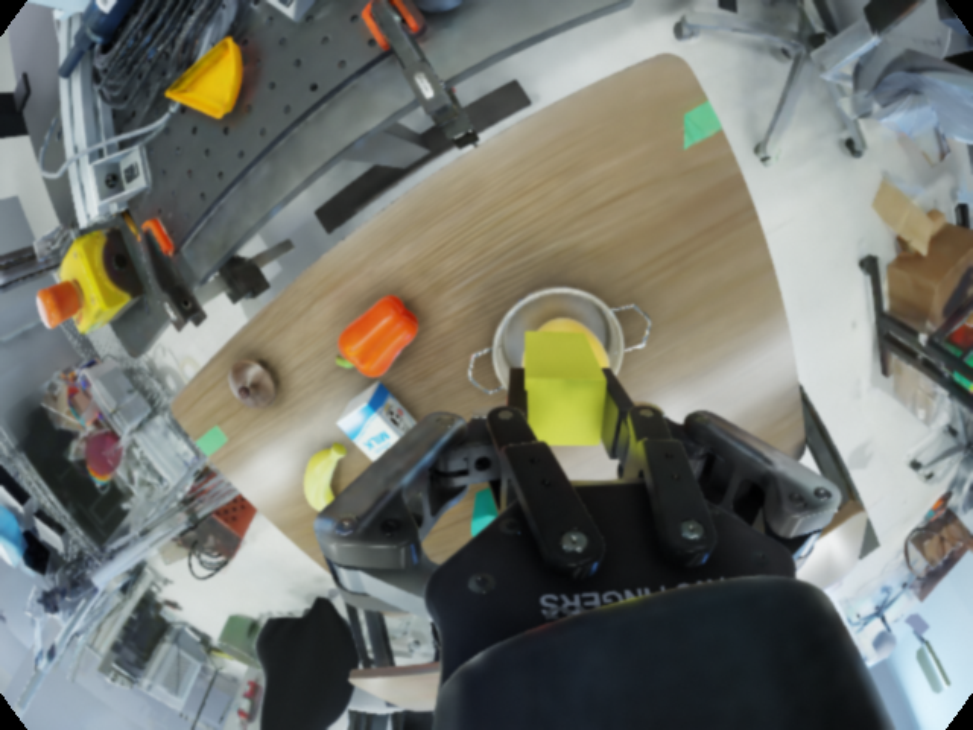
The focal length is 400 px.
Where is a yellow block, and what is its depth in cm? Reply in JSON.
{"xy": [552, 377], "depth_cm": 14.5}
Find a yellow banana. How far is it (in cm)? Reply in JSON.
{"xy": [320, 493], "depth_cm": 37.7}
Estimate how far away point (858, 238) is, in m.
0.845
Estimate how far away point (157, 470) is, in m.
1.036
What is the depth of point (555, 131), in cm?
25.4
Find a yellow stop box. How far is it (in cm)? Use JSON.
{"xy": [96, 285], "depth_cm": 24.0}
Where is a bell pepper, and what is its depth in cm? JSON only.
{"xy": [388, 329], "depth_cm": 28.6}
